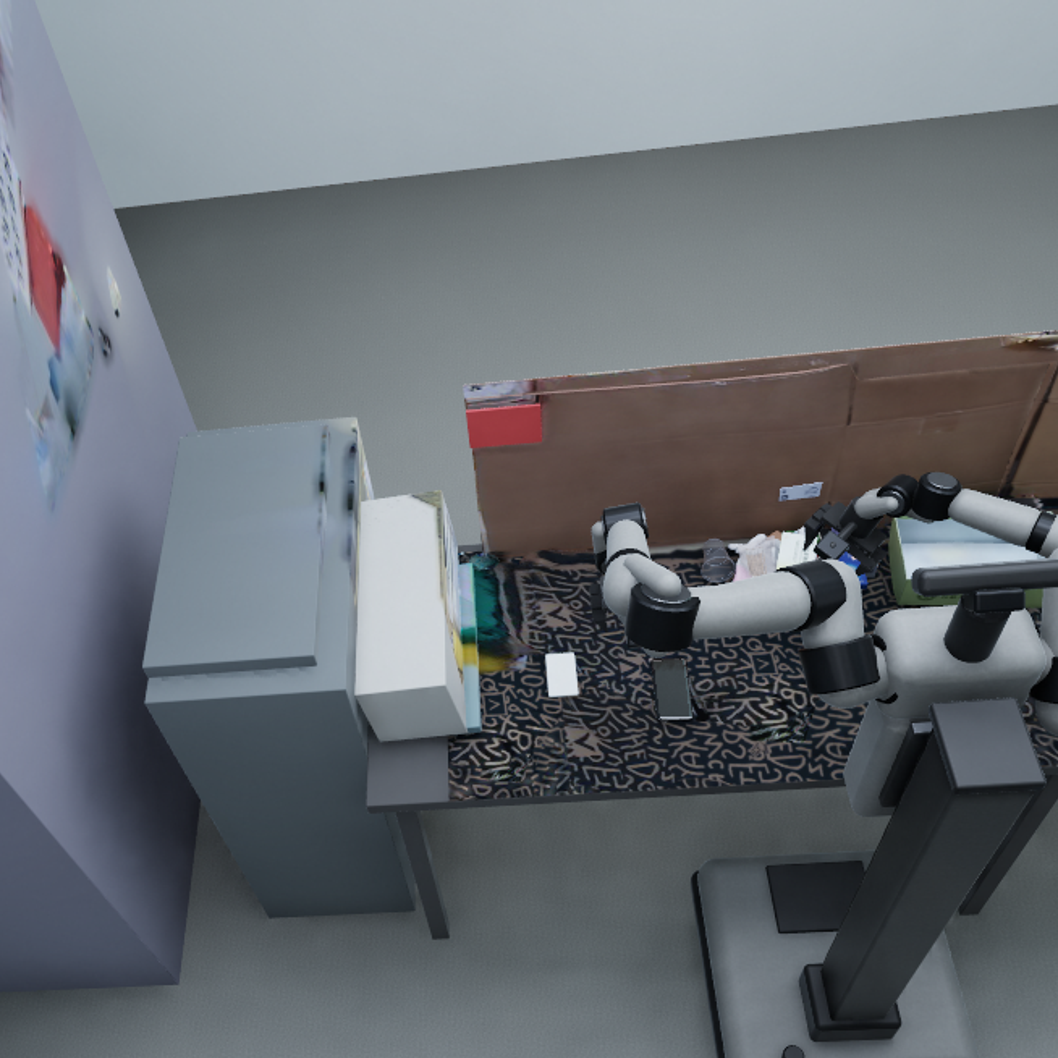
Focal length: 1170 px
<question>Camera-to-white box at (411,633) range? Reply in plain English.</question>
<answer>About 6.9 ft.</answer>
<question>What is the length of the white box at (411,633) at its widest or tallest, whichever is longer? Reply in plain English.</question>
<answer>It measures roughly 1.6 ft.</answer>
